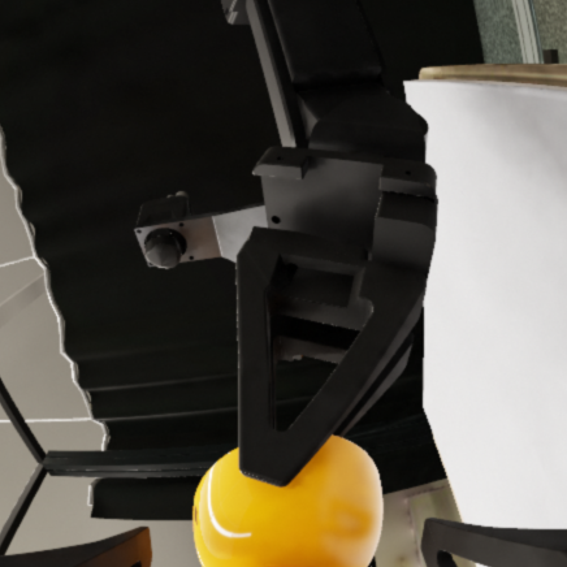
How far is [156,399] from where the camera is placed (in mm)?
1564

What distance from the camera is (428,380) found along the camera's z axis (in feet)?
1.990

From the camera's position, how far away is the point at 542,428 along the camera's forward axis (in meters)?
0.255

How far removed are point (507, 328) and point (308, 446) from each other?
0.861 ft

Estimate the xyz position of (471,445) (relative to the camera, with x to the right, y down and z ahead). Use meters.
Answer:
(0.217, 0.185, 0.424)

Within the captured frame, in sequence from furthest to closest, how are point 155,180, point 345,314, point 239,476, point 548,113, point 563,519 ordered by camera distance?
point 155,180, point 563,519, point 548,113, point 345,314, point 239,476

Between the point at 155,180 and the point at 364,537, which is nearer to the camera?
the point at 364,537

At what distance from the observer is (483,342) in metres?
0.367

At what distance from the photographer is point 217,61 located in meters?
1.163

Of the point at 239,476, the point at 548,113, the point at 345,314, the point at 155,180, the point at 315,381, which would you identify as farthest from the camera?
the point at 315,381

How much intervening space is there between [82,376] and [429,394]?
1404mm

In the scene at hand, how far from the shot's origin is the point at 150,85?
46.68 inches

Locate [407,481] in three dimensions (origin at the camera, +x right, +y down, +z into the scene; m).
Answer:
(0.454, 0.710, 1.349)

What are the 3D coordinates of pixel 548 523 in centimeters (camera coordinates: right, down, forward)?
(20.4, 18.1, 23.8)

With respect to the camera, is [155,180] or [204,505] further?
[155,180]

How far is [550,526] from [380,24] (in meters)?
1.319

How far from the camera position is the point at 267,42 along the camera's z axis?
0.808ft

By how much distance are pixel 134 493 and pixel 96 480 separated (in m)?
0.209

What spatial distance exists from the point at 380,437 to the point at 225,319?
2.203 feet

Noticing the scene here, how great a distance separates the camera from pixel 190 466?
137.8 centimetres

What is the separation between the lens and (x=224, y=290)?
1456mm

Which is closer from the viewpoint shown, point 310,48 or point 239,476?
point 239,476

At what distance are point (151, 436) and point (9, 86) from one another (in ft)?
4.935
